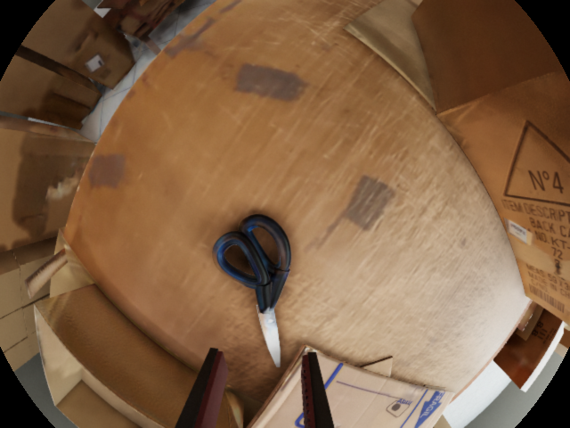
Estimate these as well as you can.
Between the triangular cardboard scrap at (383, 368) and the spot at (150, 110), the one lying at greater depth is the triangular cardboard scrap at (383, 368).
The 3D distance between the triangular cardboard scrap at (383, 368) and the spot at (327, 191) comes to 10.1 inches.
The spot at (356, 304) is at a depth of 8.6 inches.
Relative to the camera, the spot at (327, 191) sits at a depth of 8.1 inches.
The segment joining the spot at (240, 186) and the spot at (199, 154) has a length of 2.2 inches.
In this image, the depth of the spot at (199, 154) is roughly 7.9 inches.
In this image, the depth of the spot at (432, 219) is roughly 8.2 inches.
In camera coordinates, the spot at (240, 186) has a depth of 8.1 inches.
